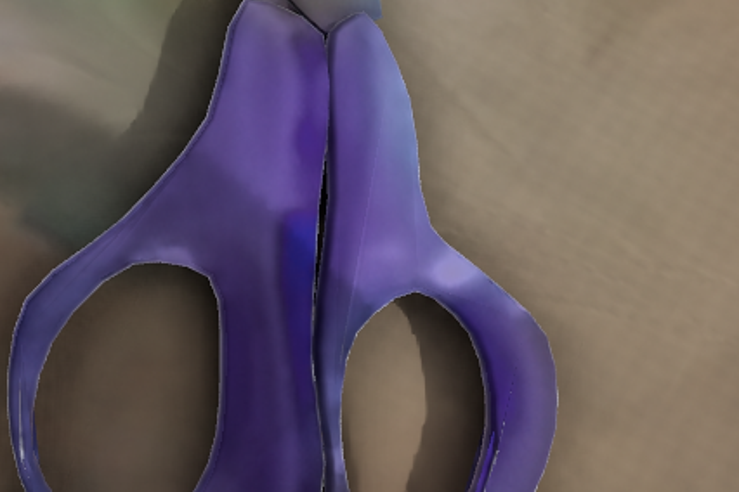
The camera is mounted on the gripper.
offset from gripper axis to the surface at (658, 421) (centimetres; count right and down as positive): 4.3, 2.0
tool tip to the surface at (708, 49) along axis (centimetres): 3.9
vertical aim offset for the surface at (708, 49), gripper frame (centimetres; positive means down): -1.4
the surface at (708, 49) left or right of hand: right
